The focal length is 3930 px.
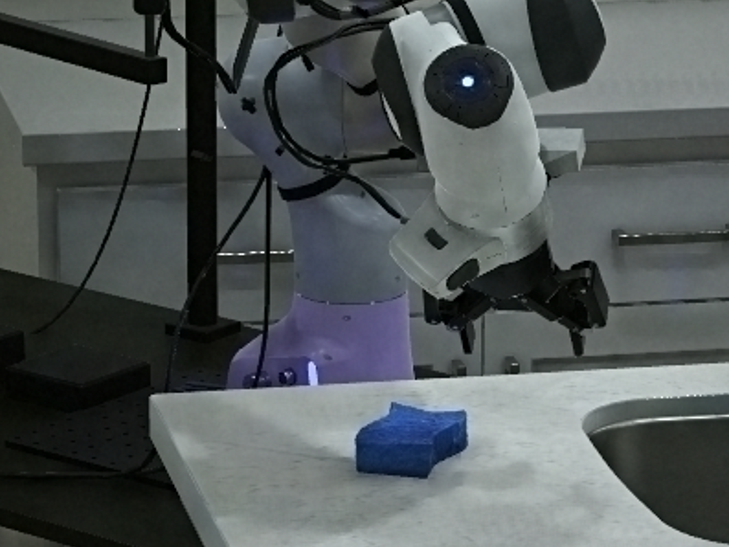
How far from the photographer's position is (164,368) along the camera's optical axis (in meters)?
4.168

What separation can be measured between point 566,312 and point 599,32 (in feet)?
0.817

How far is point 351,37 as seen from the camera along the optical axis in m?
3.607

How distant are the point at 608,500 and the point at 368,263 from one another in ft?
2.089

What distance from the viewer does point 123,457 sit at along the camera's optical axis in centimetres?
386.1

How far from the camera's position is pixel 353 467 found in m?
3.262

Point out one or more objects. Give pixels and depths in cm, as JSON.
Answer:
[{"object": "blue sponge", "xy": [426, 439], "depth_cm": 324.7}]

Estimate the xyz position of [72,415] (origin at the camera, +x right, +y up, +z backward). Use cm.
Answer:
(-29.6, -14.4, -398.9)

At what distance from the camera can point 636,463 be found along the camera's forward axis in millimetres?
3462

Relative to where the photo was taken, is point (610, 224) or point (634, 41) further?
point (634, 41)

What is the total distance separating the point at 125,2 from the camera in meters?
5.077

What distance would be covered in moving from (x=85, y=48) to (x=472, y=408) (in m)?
0.502

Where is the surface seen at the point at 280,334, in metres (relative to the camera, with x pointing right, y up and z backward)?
(-0.082, -0.060, -3.822)

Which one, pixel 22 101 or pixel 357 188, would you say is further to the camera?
pixel 22 101

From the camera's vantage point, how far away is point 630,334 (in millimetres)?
4666

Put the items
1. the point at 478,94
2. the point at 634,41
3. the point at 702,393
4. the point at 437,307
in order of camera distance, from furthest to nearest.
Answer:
the point at 634,41
the point at 702,393
the point at 437,307
the point at 478,94

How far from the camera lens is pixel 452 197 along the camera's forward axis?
9.995ft

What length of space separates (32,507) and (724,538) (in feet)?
2.240
